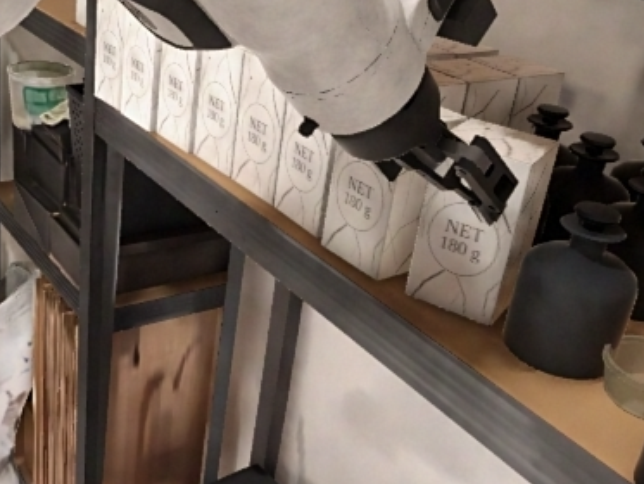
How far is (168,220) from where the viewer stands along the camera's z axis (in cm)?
151.8

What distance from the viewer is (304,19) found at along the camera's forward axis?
1.382ft

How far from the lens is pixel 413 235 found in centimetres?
75.8

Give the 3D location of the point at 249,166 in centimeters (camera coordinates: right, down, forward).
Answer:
(-7.7, -8.0, 88.5)

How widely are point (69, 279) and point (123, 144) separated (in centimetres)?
53.4

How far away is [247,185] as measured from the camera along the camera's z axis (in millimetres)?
894

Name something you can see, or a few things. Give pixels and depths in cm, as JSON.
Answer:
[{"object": "standing white box", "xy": [256, 171], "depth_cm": 87.7}]

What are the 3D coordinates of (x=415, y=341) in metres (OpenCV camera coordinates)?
(0.074, 0.079, 0.694)

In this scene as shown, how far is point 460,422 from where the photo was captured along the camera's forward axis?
26.35 inches

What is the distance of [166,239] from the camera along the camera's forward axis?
1496 mm

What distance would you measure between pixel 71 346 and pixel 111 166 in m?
0.440

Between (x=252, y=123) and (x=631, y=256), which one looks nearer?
(x=631, y=256)

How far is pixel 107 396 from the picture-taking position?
1.532 m

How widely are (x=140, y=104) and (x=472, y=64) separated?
0.396 metres

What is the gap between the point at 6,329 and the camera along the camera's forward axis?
1.735 m

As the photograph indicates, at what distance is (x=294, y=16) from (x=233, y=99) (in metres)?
0.476
